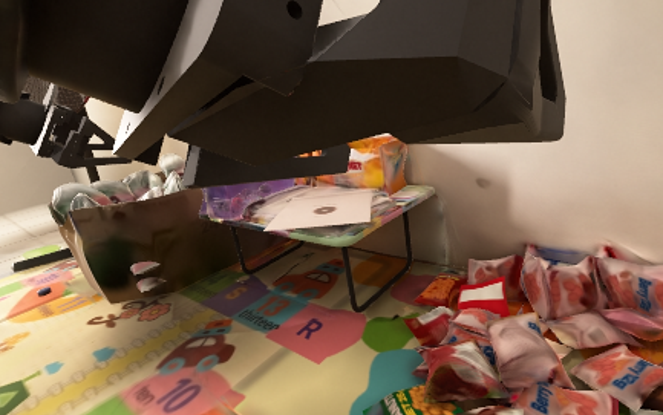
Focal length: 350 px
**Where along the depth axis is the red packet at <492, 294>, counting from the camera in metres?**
0.583 meters

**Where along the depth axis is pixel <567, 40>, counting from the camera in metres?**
0.506 meters

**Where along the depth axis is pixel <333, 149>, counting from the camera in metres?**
0.179 meters

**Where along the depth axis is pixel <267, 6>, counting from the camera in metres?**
0.045 meters

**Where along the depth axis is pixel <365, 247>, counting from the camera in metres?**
0.916 meters

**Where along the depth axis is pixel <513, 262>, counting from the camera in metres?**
0.641 meters

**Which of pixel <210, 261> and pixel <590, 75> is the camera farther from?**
pixel <210, 261>

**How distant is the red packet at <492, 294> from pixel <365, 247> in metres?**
0.383 meters

